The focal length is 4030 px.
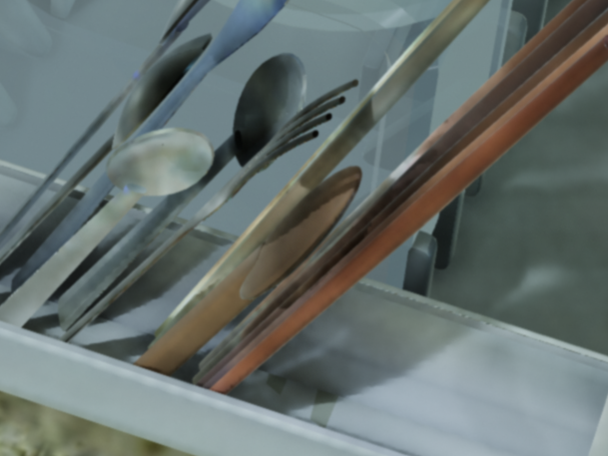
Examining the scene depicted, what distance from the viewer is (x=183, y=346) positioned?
1142mm

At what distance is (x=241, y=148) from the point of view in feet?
3.569

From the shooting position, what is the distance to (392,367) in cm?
117.1

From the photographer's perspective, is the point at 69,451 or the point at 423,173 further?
the point at 69,451

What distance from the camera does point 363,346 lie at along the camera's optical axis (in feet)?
3.833

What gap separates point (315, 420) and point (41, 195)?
0.105 metres

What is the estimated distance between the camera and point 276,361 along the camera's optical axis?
1179 mm

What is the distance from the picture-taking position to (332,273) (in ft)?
3.566

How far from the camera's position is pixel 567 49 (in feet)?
3.259

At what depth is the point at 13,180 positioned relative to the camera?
116.7 cm

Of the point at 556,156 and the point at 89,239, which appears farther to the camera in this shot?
the point at 556,156

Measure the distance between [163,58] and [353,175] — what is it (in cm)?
6.0

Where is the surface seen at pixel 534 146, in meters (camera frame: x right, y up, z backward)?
(0.073, 0.026, -1.279)

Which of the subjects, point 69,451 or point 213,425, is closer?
point 213,425

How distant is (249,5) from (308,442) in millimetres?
127

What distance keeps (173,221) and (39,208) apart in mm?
41

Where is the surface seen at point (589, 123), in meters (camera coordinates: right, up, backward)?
(0.091, 0.033, -1.286)
